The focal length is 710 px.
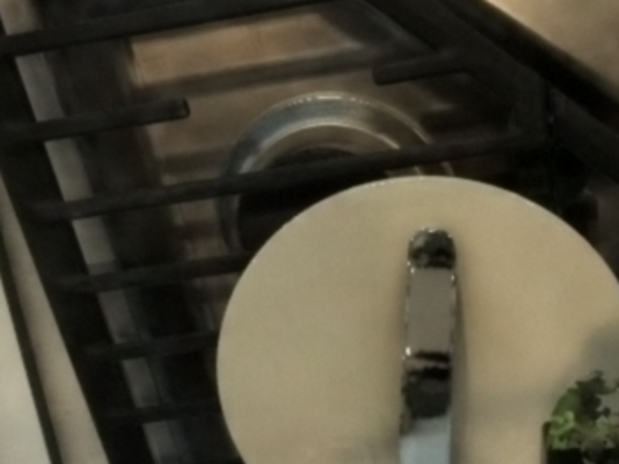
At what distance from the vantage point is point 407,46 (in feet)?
1.194

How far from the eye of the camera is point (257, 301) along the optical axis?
0.330 meters

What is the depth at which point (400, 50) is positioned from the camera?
365mm

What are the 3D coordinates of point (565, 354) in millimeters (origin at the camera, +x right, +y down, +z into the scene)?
(118, 55, 303)

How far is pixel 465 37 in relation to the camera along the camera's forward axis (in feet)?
0.970

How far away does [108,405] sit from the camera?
14.66 inches

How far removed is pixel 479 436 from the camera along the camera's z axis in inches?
12.62

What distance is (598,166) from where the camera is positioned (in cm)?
29.4

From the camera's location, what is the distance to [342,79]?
0.375 m

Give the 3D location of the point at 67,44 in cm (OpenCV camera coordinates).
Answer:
(-9.4, -7.4, 33.4)

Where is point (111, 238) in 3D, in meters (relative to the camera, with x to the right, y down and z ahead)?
(-0.096, 0.006, 0.396)

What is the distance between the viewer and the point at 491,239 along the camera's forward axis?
29.9cm
